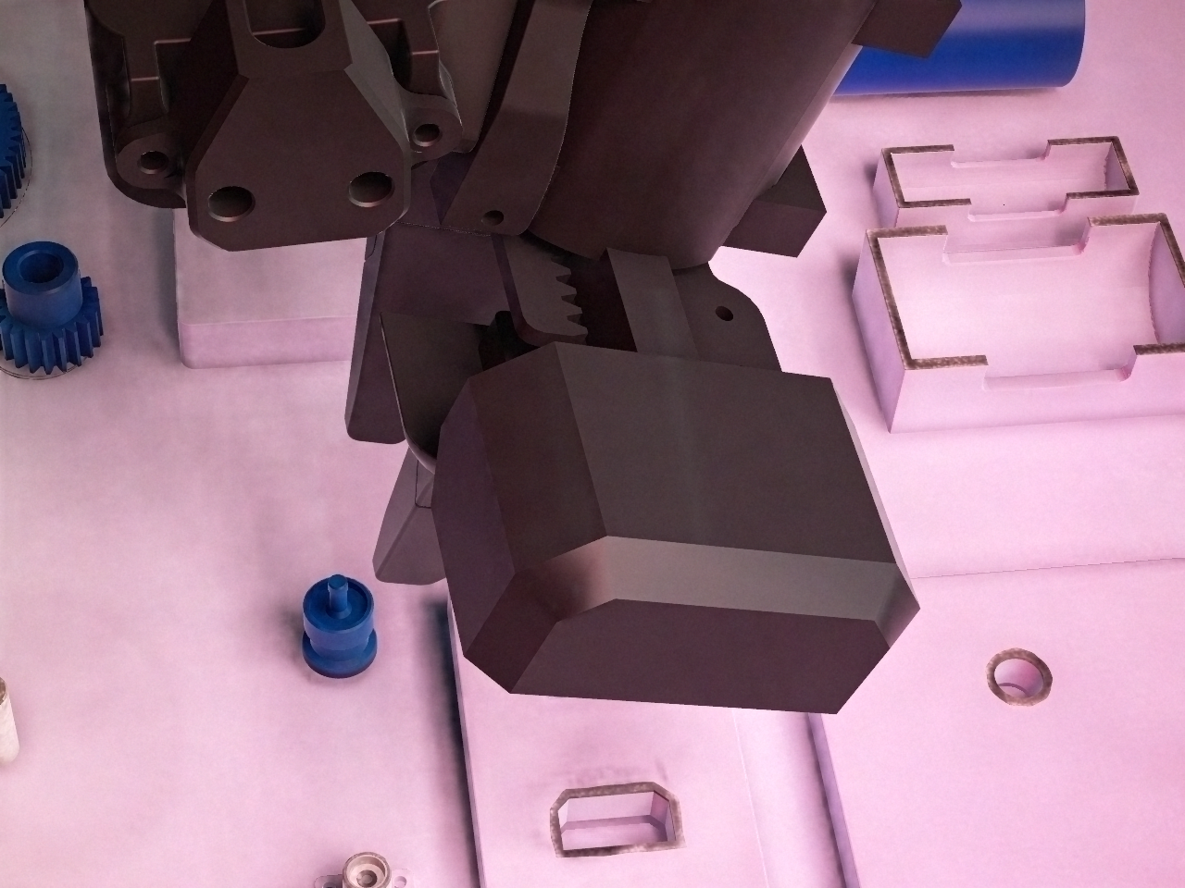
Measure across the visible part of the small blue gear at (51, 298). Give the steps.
Real size: about 2.7 cm
Endpoints: (51, 242), (51, 372)
Size in pixels = 372 - 242 = 130 px
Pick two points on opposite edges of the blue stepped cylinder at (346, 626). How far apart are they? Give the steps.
Real size: about 1.3 cm
Endpoints: (304, 626), (373, 626)
Size in pixels = 373 - 304 = 69 px
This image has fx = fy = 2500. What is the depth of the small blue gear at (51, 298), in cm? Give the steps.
Depth = focal length * real size / size in pixels = 2500 * 2.7 / 130 = 51.9 cm
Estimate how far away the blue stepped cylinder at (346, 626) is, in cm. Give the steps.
Depth = focal length * real size / size in pixels = 2500 * 1.3 / 69 = 47.1 cm
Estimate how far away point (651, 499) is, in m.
0.324
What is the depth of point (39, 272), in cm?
51.1
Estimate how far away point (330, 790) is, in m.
0.455
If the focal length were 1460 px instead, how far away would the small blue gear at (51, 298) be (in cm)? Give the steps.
Depth = focal length * real size / size in pixels = 1460 * 2.7 / 130 = 30.3 cm
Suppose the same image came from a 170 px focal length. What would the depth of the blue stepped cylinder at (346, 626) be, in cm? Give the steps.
Depth = focal length * real size / size in pixels = 170 * 1.3 / 69 = 3.2 cm
